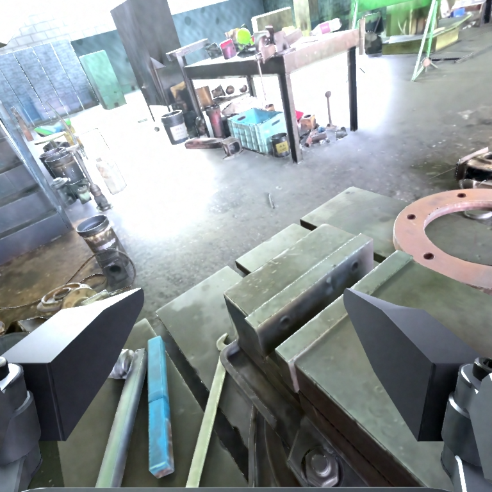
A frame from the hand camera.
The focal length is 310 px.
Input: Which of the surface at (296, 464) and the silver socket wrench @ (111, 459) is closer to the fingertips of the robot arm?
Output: the surface at (296, 464)
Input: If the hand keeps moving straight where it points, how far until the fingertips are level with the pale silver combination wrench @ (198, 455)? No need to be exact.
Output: It's 15 cm.
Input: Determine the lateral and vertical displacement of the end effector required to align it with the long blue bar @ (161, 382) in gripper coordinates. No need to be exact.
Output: It's 11 cm to the left and 23 cm down.
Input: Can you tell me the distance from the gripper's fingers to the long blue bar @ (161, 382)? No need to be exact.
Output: approx 34 cm
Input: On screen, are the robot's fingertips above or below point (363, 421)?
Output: In the photo, the robot's fingertips are above point (363, 421).
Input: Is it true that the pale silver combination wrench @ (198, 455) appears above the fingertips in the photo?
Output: No.
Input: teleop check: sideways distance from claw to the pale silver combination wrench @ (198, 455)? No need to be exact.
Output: Probably 5 cm to the left.
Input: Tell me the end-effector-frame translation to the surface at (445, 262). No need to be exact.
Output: In the end effector's own frame, reaching the surface at (445, 262) takes a move of 29 cm to the right, 9 cm down and 32 cm forward.
